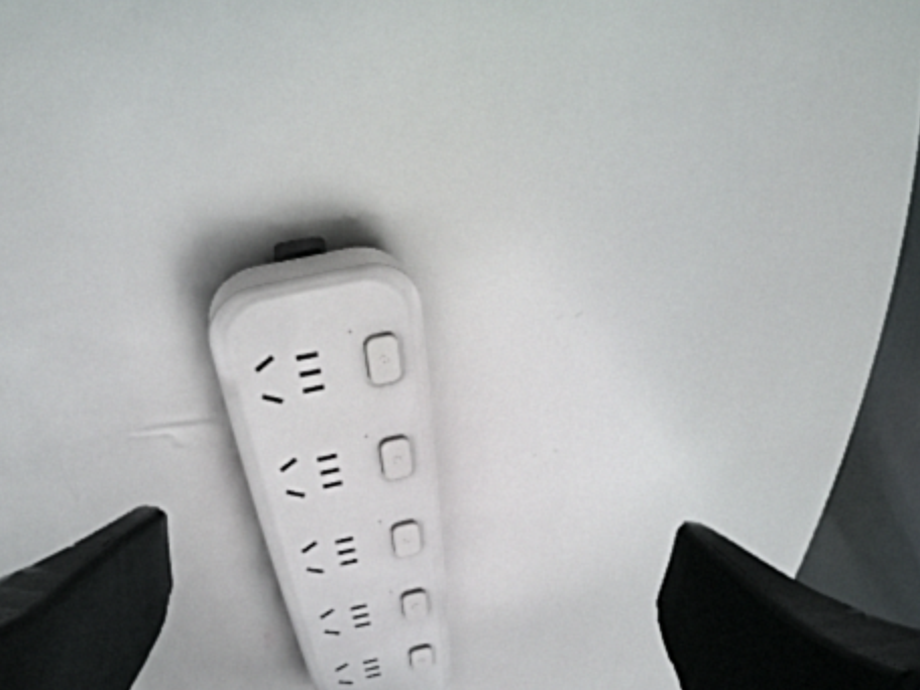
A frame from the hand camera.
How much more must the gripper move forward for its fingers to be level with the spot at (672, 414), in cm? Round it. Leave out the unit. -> 19
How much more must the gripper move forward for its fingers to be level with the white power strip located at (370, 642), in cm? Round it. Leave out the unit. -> 14
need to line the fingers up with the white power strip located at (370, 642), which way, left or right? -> left
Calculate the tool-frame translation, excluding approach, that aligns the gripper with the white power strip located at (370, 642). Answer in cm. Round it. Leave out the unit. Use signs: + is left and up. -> (2, -13)
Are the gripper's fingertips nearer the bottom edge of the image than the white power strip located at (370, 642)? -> no
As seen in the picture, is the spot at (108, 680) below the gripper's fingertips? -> yes
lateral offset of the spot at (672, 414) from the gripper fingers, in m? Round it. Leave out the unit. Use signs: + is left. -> -0.13
